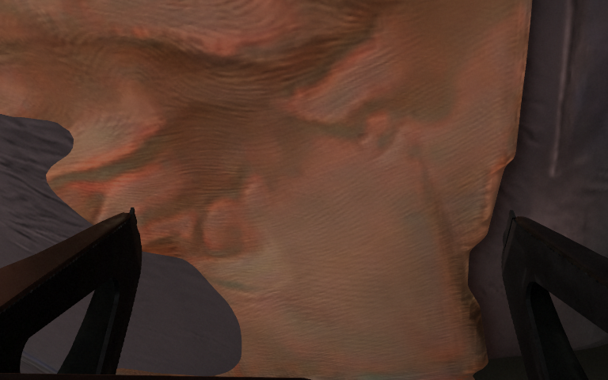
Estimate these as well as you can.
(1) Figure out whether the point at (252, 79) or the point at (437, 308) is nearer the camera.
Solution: The point at (252, 79).
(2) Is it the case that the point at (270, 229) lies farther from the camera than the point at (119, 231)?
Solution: Yes.
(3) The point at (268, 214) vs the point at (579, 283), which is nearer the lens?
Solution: The point at (579, 283).
